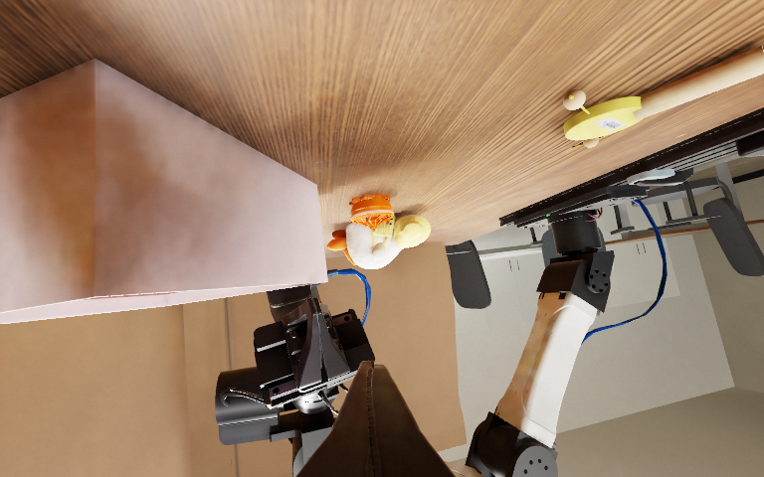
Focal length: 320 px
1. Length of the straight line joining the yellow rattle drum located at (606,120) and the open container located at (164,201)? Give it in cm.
Roughly 27.5 cm.
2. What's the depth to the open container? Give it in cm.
Roughly 14.3 cm.
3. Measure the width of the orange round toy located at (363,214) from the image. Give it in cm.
Roughly 4.6 cm.
